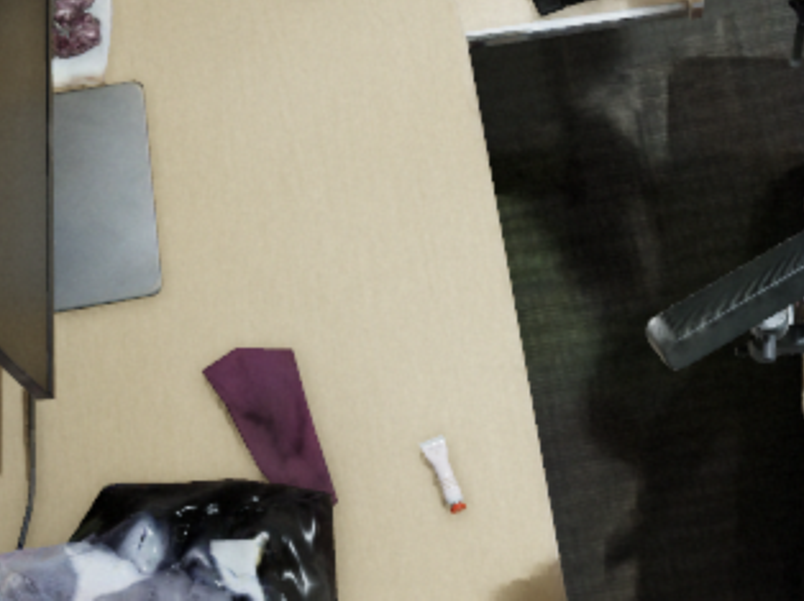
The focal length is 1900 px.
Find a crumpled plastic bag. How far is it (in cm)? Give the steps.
Position in the image: (180, 533)
Edges: (69, 539), (335, 539)
Apparent span = 335 - 69 = 266 px
Real span ≈ 25.5 cm
Distance = focal length × real span / apparent span = 1900 × 25.5 / 266 = 182.1 cm
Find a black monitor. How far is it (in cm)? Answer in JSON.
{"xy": [26, 190], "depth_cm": 173.5}
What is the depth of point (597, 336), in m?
2.697
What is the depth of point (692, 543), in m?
2.572
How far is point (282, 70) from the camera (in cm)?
204.5
